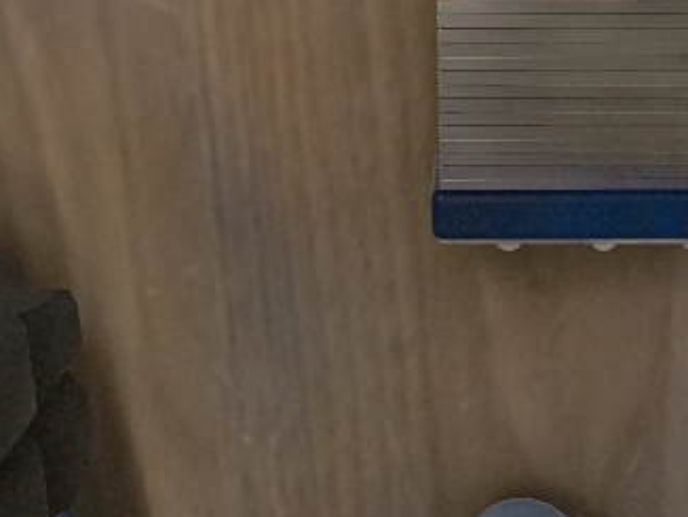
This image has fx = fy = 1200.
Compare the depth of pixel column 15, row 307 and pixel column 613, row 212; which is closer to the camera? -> pixel column 15, row 307
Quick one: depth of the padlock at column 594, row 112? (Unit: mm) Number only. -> 169
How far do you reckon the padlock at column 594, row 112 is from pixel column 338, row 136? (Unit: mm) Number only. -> 48
